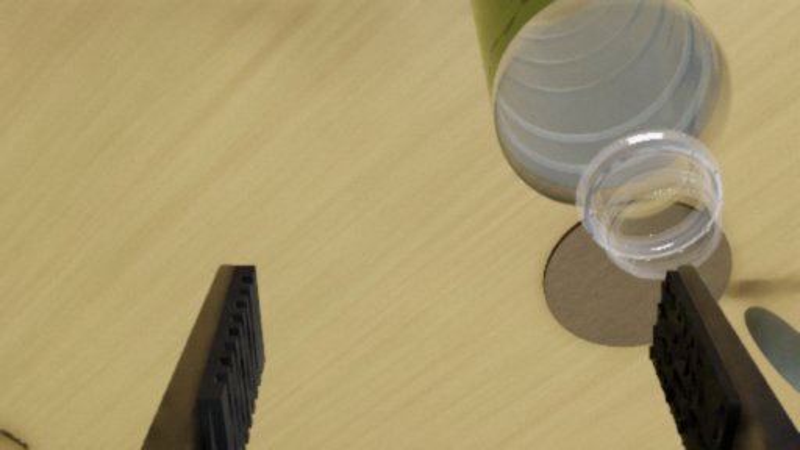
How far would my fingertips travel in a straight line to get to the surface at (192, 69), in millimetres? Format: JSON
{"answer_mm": 270}

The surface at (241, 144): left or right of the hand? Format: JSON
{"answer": "left"}

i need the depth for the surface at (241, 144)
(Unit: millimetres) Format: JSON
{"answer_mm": 430}

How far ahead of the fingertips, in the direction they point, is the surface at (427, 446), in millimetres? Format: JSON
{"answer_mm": 264}

